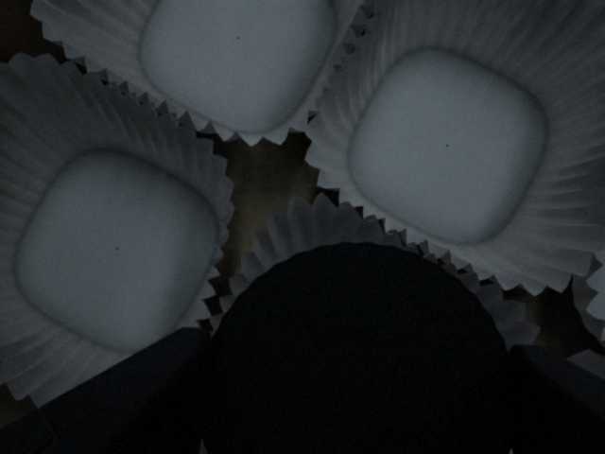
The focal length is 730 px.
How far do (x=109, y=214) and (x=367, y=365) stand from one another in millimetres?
82

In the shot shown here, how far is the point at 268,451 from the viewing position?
10.3 cm

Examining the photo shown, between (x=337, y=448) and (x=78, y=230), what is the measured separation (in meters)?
0.09

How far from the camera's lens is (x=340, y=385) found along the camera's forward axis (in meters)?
0.10

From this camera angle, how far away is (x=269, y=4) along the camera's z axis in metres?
0.17

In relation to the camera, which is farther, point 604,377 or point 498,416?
point 604,377

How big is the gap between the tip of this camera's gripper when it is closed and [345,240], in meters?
0.04

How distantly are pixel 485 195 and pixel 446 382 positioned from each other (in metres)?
0.07

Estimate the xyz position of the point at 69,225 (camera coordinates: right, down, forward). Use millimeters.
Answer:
(-52, 0, 163)

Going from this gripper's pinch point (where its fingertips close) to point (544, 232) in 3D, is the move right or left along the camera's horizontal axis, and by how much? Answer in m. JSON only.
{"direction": "right", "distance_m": 0.042}

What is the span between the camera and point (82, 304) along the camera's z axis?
161 millimetres

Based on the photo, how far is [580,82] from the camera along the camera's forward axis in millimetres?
153

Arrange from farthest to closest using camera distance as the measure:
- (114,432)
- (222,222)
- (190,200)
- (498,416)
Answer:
(190,200) > (222,222) > (498,416) > (114,432)

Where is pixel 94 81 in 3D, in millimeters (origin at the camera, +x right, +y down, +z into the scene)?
(-38, -27, 133)

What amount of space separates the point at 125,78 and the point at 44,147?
23mm

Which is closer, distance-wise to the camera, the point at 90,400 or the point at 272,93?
the point at 90,400

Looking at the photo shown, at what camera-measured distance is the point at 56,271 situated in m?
0.16

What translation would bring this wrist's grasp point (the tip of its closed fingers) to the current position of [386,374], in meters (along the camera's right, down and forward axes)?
(0.005, 0.000, -0.004)

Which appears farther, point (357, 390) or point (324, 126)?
point (324, 126)

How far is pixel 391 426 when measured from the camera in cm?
10.3

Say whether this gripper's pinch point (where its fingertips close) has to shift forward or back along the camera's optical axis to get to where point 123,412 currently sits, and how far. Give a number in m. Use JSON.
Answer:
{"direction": "back", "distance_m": 0.035}

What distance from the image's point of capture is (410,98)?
0.546 feet

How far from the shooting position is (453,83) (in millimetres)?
167

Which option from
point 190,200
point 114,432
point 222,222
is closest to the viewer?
point 114,432

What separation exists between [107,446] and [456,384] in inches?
2.17

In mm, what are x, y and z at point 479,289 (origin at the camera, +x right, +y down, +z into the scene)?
(32, 12, 133)

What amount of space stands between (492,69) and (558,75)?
0.62 inches
